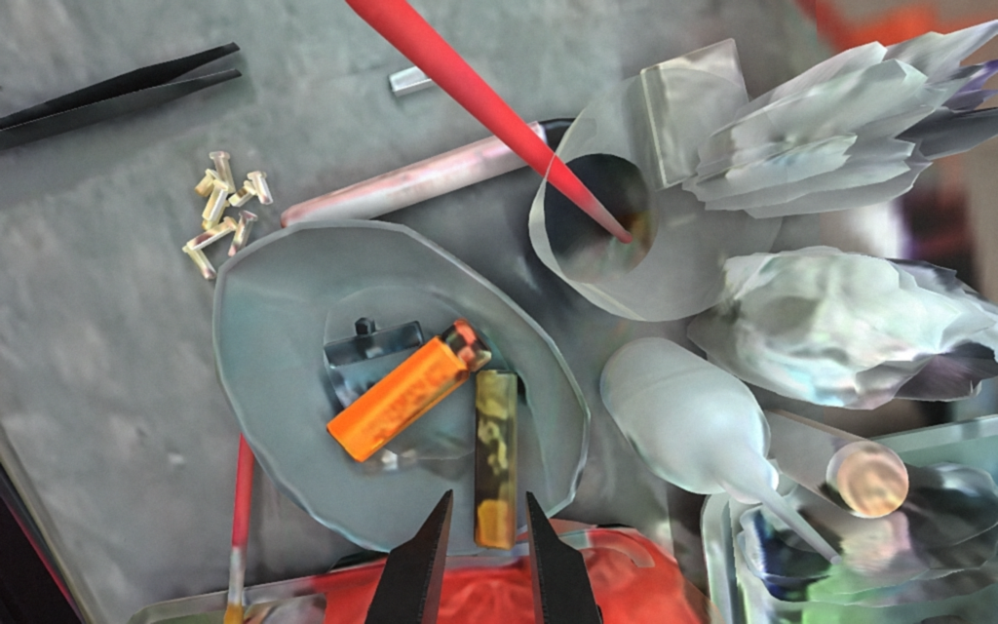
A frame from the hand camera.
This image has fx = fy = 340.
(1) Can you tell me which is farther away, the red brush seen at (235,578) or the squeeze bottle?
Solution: red brush
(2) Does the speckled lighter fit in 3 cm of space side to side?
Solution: yep
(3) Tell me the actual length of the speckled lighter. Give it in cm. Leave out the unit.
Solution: 7.4
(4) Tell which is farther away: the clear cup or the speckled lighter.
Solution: speckled lighter
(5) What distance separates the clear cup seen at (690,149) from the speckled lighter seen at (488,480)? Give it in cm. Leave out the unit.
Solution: 14.4
